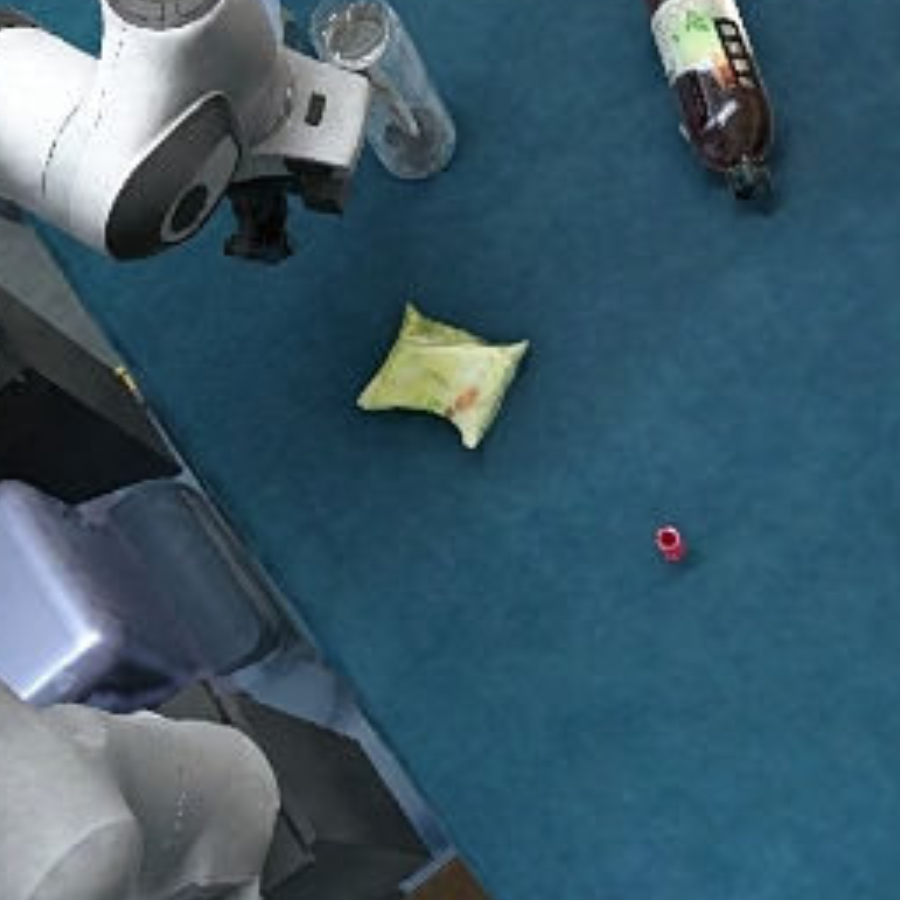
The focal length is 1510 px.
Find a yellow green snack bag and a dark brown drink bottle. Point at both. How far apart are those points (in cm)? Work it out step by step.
Yellow green snack bag: at (442, 376), depth: about 116.9 cm
Dark brown drink bottle: at (716, 61), depth: about 113.0 cm
Difference in the image plane: about 30.8 cm
Depth difference = 116.9 - 113.0 = 3.9 cm
Total distance = sqrt(difference in the image plane^2 + depth difference^2) = sqrt(30.8^2 + 3.9^2) = 31.0 cm
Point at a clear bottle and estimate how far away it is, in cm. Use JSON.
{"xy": [425, 145], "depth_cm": 121.2}
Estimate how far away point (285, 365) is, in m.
1.254
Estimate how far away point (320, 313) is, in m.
1.256
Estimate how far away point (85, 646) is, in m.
1.213
